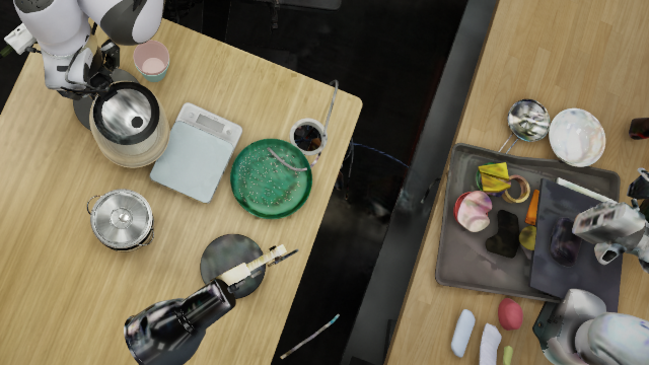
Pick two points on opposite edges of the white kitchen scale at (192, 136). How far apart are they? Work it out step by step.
Real size: about 20.3 cm
Edge pixels: (178, 192), (214, 113)
Size in pixels = sqrt((214 - 178)^2 + (192 - 113)^2) = 87 px
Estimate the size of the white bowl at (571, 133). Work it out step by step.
Real size: about 15.5 cm
Edge pixels: (577, 108), (577, 166)
Size in pixels = 166 - 108 = 58 px
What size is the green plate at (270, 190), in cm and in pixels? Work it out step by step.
Real size: about 19.1 cm
Edge pixels: (230, 178), (312, 178)
Size in pixels = 312 - 230 = 82 px
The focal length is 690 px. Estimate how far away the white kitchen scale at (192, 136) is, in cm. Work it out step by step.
Depth = focal length * real size / size in pixels = 690 * 20.3 / 87 = 161.0 cm
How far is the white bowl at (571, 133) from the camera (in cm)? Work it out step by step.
Depth = focal length * real size / size in pixels = 690 * 15.5 / 58 = 184.4 cm
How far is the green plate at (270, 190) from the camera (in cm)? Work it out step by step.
Depth = focal length * real size / size in pixels = 690 * 19.1 / 82 = 160.7 cm
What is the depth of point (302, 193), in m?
1.622
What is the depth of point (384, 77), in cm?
250.6
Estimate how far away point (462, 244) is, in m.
1.765
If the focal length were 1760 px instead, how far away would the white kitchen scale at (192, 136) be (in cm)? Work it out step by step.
Depth = focal length * real size / size in pixels = 1760 * 20.3 / 87 = 410.7 cm
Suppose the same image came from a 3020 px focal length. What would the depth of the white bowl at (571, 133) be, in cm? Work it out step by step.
Depth = focal length * real size / size in pixels = 3020 * 15.5 / 58 = 807.1 cm
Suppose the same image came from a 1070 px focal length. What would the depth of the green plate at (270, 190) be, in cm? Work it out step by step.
Depth = focal length * real size / size in pixels = 1070 * 19.1 / 82 = 249.2 cm
